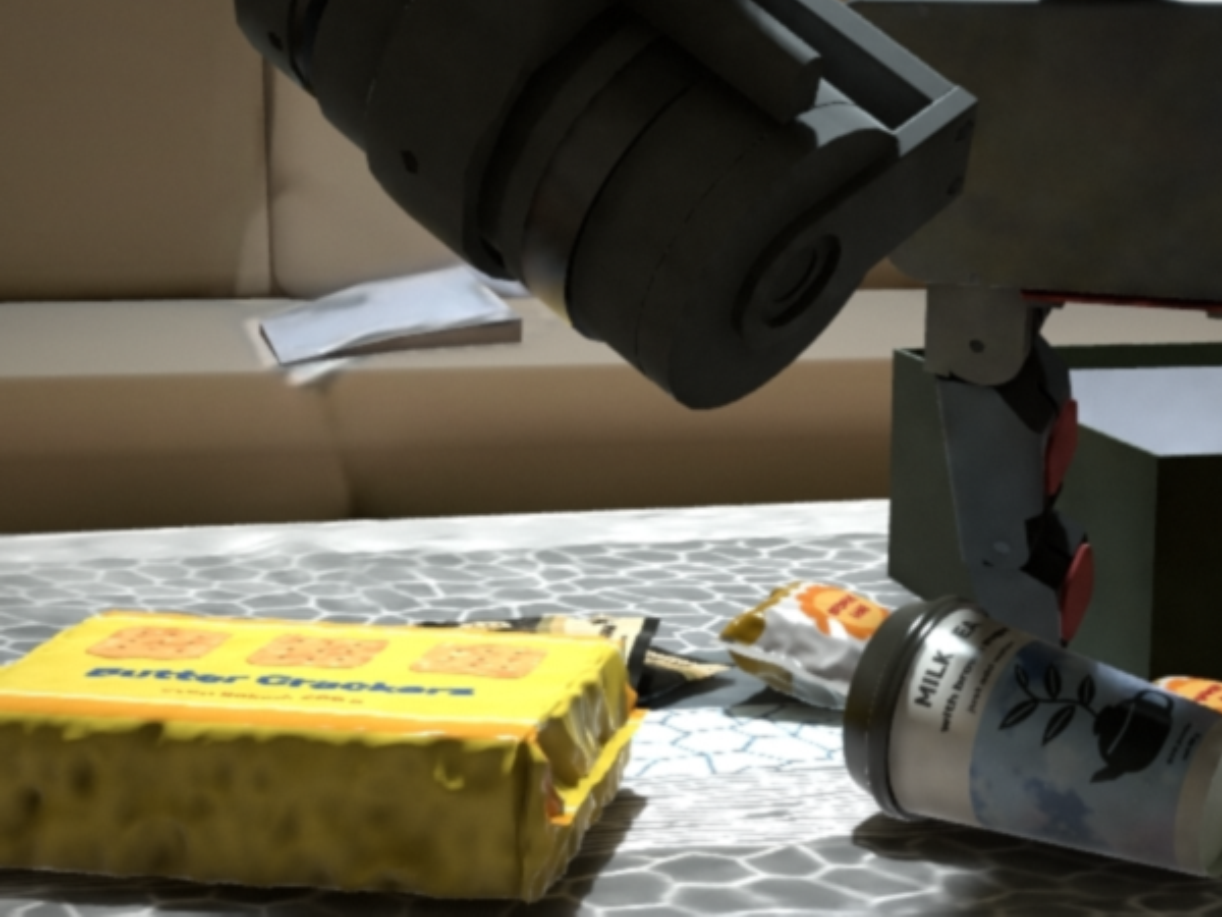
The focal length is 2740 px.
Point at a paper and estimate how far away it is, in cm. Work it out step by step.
Pixel: (453, 298)
Edges: (258, 328), (504, 303)
Apparent size = sqrt((504 - 258)^2 + (328 - 303)^2) = 247 px
True size: about 20.5 cm
Distance from the camera = focal length * true size / apparent size = 2740 * 20.5 / 247 = 227.4 cm
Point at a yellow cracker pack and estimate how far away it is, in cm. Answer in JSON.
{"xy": [392, 754], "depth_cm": 89.2}
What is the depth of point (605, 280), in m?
0.569
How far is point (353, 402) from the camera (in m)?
2.019
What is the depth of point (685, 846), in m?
0.969
